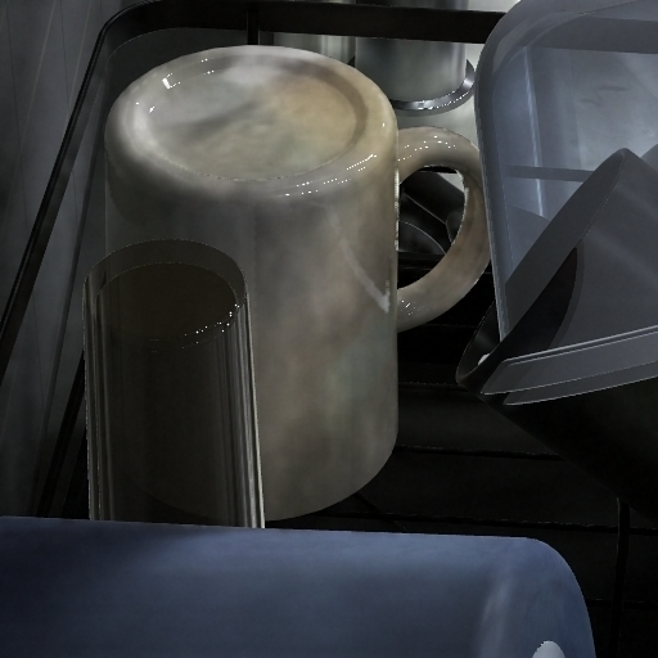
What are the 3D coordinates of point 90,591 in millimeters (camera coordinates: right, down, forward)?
(-46, 51, 435)

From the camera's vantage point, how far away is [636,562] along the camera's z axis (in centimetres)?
62.5

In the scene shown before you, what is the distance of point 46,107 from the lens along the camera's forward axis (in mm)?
691

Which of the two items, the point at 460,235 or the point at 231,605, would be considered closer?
the point at 231,605

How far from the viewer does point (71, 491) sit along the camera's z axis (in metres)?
0.59

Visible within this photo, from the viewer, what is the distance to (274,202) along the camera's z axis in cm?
53.2

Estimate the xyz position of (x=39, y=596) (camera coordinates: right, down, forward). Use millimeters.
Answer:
(-56, 52, 438)

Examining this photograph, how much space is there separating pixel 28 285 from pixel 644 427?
15.3 centimetres

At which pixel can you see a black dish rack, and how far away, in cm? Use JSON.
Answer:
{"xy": [436, 25], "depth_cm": 64.1}

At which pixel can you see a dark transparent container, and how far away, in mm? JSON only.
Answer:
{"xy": [138, 381], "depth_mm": 486}

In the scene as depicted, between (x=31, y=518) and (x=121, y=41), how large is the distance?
0.21m

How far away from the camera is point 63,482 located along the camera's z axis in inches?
26.30

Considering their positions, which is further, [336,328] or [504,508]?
[504,508]

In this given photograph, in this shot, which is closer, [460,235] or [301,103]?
[301,103]

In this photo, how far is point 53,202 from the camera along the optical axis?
1.869 feet

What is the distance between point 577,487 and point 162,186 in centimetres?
17.6

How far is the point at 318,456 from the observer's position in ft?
1.91

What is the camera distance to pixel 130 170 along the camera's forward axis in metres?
0.54

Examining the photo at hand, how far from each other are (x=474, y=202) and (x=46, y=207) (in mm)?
116
